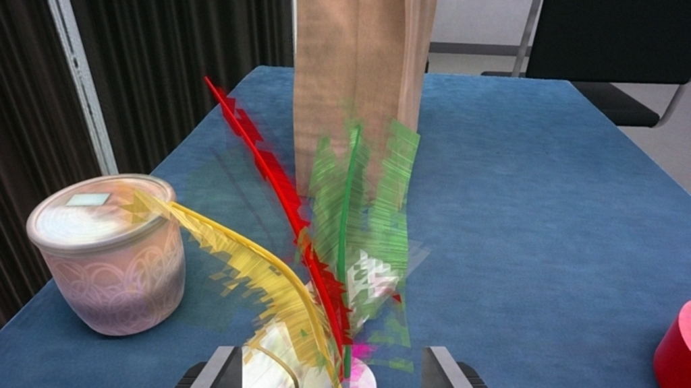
Relative to the gripper's current aim, how far over and up or down is the spot at pixel <409, 7>? 61 mm to the right; 200 mm up
Would a 400 mm advance of the TCP along its approach vector fall short of the spot at pixel <409, 7>? (Y/N) N
Is the spot at pixel <500, 345> still farther away than 210 mm along the line the tool tip is pointing? (Y/N) N
